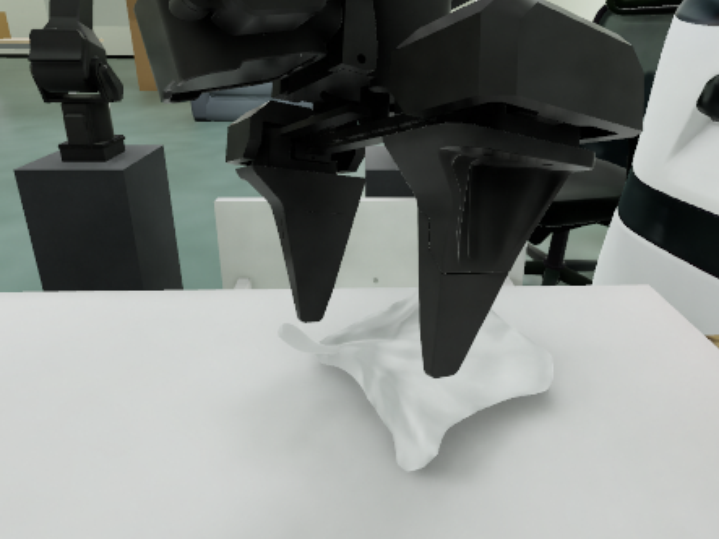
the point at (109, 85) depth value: 65.5 cm
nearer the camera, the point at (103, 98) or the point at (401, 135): The point at (401, 135)
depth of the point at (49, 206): 68.1 cm
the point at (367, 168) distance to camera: 66.1 cm
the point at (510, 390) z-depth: 25.6 cm
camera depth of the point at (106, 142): 69.0 cm
